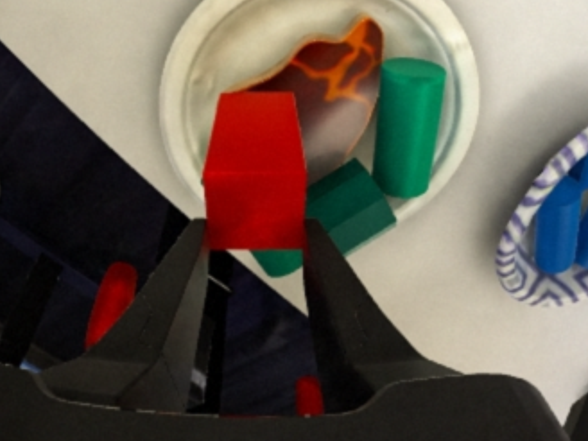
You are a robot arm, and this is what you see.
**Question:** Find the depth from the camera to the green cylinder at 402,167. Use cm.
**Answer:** The camera is 19.2 cm from the green cylinder at 402,167.

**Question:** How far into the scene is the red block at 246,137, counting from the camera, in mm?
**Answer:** 134 mm or so.

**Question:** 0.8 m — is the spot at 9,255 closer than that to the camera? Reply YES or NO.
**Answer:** NO

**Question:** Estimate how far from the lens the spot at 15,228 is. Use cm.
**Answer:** Roughly 108.0 cm.

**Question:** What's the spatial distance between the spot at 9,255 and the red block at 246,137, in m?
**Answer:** Somewhere around 1.478 m.

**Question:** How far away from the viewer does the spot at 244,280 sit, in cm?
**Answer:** Somewhere near 135.9 cm.

